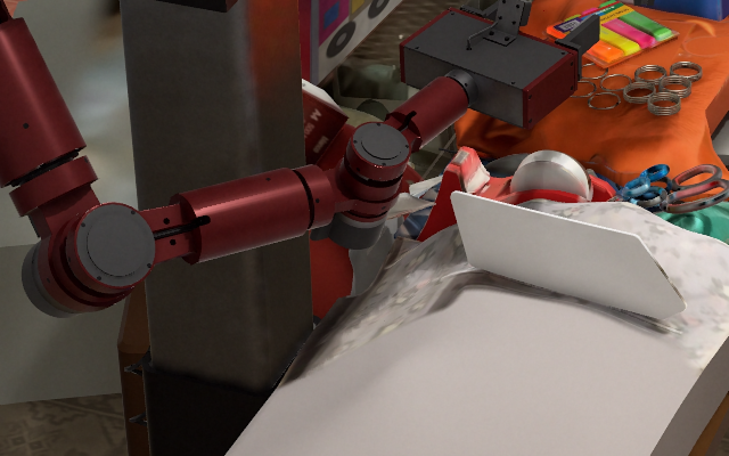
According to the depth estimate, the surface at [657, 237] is 2.57 meters from the camera.
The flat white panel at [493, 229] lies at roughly 2.54 meters from the camera.
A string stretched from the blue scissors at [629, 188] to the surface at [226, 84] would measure 0.43 meters.
